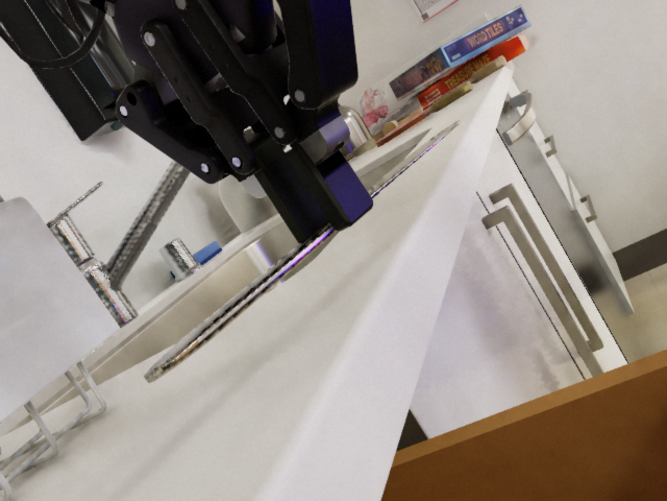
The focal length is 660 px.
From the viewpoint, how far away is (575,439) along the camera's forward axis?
0.875 ft

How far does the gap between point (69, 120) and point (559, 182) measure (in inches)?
49.19

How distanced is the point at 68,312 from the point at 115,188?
86.7 centimetres

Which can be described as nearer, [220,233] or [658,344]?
[220,233]

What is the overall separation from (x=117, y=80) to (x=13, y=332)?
90.6 centimetres

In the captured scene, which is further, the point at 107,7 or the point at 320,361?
the point at 107,7

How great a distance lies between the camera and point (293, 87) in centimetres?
23.3

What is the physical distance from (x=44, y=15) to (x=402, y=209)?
92.4 centimetres

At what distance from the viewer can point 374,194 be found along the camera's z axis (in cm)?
28.1

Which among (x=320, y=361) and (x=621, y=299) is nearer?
(x=320, y=361)

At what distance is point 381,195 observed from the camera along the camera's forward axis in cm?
60.6

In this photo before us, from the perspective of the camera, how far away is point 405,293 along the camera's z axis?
0.314 meters

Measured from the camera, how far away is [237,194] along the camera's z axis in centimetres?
131.0

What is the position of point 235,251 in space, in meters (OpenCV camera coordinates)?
(-0.184, 0.001, 1.237)

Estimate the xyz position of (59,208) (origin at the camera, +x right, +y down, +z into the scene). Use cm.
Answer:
(-43.6, -6.7, 105.8)

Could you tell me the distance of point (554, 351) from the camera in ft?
2.363

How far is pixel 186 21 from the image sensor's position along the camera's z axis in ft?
0.787
